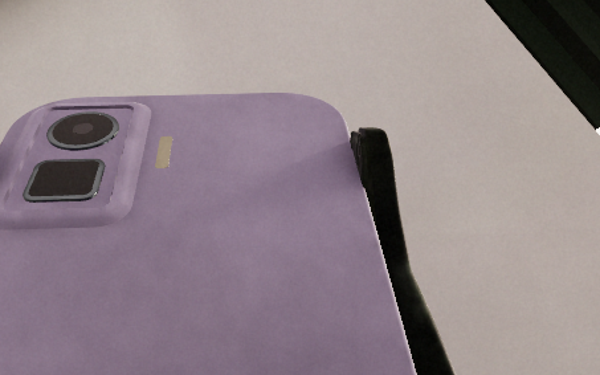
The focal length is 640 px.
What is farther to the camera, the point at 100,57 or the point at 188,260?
the point at 100,57

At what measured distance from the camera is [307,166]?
130 millimetres

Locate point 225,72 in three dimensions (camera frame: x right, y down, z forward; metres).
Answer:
(-0.075, -0.116, 0.640)

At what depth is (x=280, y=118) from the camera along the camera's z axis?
5.71 inches

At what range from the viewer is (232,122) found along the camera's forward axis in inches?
5.63

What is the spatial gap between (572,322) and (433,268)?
5.46 inches

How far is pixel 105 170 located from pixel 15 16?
0.582 metres

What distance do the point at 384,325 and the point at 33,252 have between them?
60 mm

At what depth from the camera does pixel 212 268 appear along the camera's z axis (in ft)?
0.347

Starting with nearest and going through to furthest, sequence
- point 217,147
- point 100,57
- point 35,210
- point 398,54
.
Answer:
point 35,210, point 217,147, point 100,57, point 398,54

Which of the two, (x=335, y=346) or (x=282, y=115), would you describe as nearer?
(x=335, y=346)

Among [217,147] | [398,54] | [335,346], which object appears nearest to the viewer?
[335,346]

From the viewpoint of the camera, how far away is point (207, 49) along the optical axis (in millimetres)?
644

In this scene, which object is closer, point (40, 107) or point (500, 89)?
point (40, 107)

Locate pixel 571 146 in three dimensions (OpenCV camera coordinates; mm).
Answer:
(277, -42, 668)

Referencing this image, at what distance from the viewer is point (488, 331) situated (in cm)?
60.4

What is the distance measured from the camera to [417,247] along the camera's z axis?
617 millimetres

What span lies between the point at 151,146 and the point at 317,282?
52 mm

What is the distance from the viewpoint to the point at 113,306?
3.87 inches

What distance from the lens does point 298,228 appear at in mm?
114

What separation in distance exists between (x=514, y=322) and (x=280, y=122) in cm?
52.7

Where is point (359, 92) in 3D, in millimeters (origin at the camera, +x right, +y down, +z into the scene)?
(61, -97, 653)

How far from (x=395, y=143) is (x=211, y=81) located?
0.638 ft
